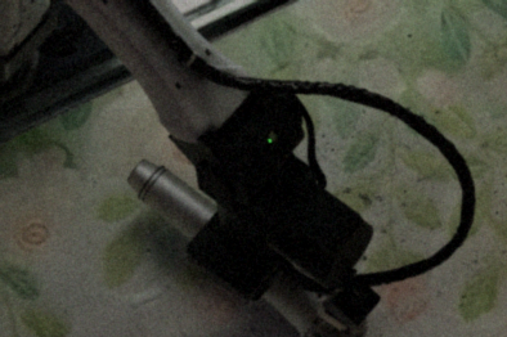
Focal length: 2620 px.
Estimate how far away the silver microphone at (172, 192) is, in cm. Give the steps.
Real size ~ 3.4 cm
Opposite edges: (157, 212), (182, 180)
Apparent size = sqrt((182 - 157)**2 + (212 - 180)**2) = 41 px
Distance = focal length * real size / apparent size = 2620 * 3.4 / 41 = 217.3 cm
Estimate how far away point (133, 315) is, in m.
2.19
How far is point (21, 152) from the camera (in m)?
2.24
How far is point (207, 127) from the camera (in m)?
1.90
